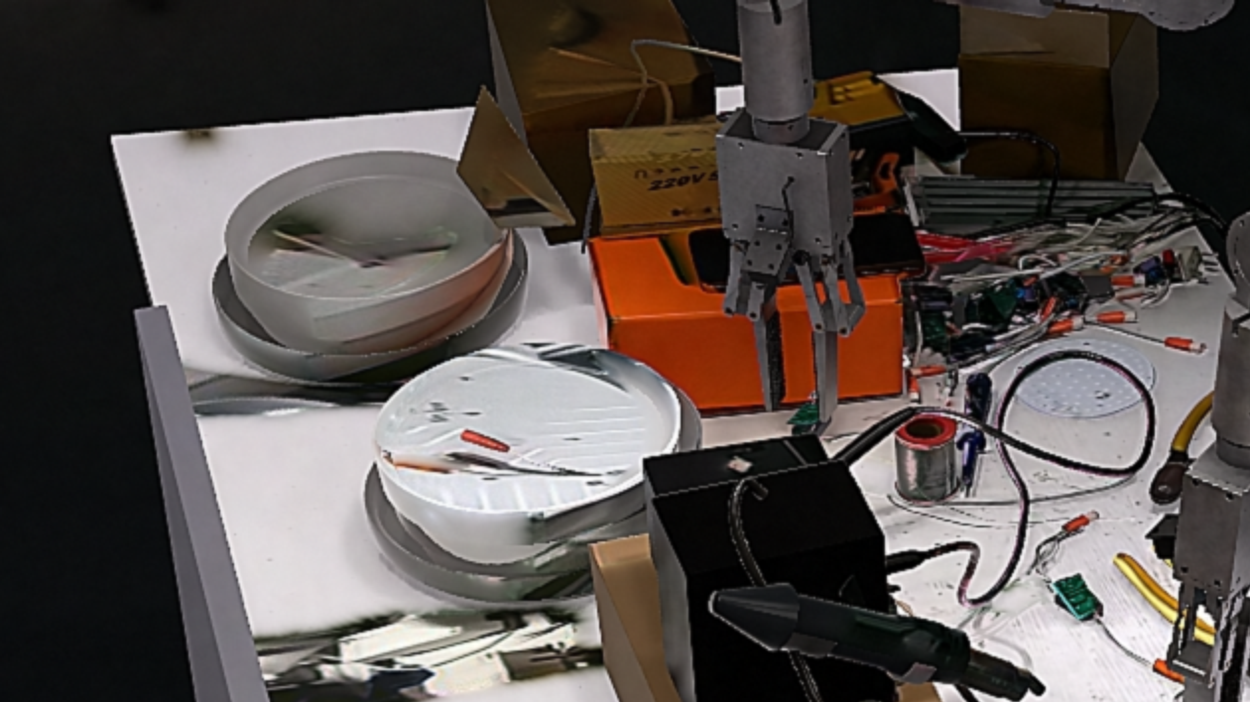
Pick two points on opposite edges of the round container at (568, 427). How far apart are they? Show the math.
True span ≈ 21.5 cm
Edges: (389, 497), (670, 388)
Span in the image = sqrt((670 - 389)^2 + (497 - 388)^2) = 301 px
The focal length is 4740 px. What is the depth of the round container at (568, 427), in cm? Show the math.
Distance = focal length * true span / span in the image = 4740 * 21.5 / 301 = 338.6 cm
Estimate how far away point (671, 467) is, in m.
3.008
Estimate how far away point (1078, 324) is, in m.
3.432
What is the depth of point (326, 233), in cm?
351.7
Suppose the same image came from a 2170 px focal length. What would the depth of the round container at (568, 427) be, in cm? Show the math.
Distance = focal length * true span / span in the image = 2170 * 21.5 / 301 = 155.0 cm
